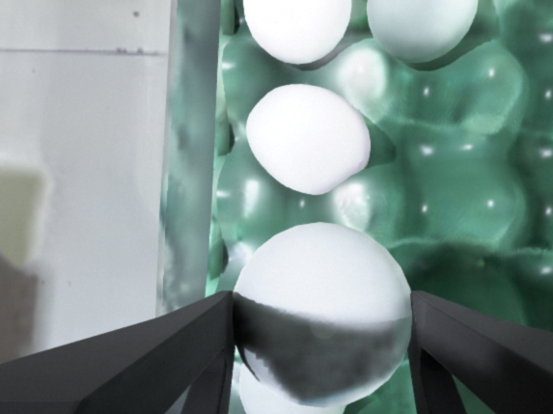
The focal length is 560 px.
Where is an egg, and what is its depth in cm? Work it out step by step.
Pixel: (310, 317)
Edge pixels: (322, 221), (322, 408)
Size in pixels = 408 - 221 = 187 px
Real size ≈ 3.9 cm
Depth = focal length · real size / size in pixels = 560 · 3.9 / 187 = 11.7 cm
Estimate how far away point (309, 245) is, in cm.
11.6
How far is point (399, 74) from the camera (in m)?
0.23
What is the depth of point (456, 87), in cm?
22.4
